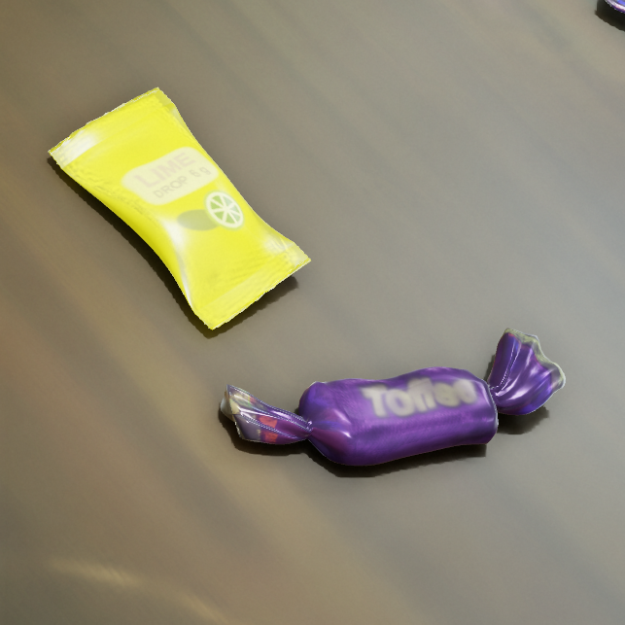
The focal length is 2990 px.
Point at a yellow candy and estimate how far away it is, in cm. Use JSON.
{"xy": [159, 182], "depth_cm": 71.5}
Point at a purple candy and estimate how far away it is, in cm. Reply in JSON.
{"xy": [396, 412], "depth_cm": 69.6}
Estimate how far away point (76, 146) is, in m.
0.718
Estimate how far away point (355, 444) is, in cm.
68.4
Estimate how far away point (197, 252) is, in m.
0.706
